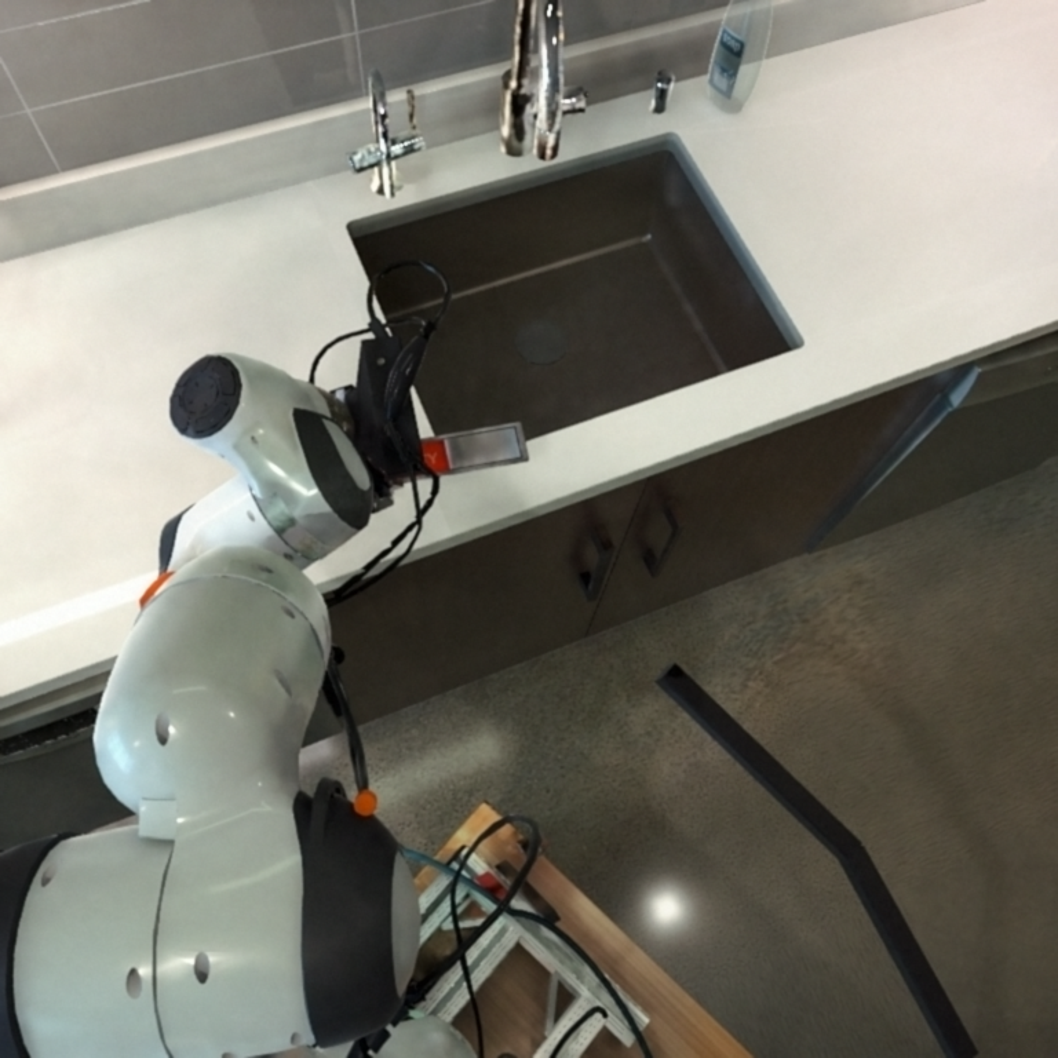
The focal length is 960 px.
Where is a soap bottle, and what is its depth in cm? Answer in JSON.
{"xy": [745, 40], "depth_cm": 135.0}
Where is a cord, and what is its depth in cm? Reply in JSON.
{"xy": [558, 930], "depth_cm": 106.1}
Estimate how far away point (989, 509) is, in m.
2.204
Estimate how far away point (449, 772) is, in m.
1.898
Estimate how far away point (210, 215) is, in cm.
133.7
